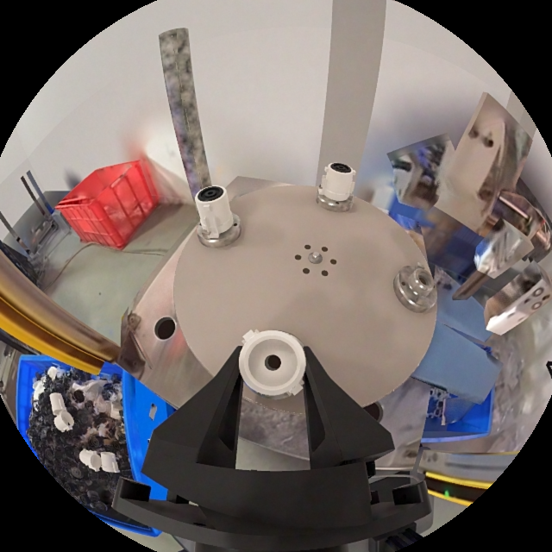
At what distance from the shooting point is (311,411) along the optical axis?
0.095m

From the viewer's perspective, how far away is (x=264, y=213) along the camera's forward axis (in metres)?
0.265

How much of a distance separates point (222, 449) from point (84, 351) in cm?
28.0

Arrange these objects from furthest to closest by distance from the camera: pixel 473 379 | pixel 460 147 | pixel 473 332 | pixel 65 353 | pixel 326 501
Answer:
pixel 473 332 > pixel 473 379 > pixel 65 353 > pixel 460 147 > pixel 326 501

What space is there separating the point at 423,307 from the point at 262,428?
9.51 inches

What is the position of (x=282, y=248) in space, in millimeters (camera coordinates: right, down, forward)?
(7, -30, 228)

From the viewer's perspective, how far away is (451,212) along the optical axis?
17.3 centimetres

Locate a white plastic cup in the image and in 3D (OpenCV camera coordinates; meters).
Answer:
[290,361], at (0.008, 0.051, 0.115)

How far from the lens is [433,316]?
0.582 ft

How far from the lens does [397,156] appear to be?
0.172 metres

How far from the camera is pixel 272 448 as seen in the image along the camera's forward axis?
0.203 m

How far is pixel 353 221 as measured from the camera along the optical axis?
0.850 ft

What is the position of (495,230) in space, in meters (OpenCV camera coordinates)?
(0.191, -0.039, 0.104)

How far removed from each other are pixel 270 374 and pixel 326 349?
0.069 meters

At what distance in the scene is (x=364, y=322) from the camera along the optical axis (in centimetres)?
17.8

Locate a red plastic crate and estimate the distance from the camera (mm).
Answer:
(121, 197), 1131 mm

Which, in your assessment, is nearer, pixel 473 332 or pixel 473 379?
pixel 473 379

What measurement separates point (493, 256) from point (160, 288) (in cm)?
47.5

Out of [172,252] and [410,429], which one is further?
[172,252]
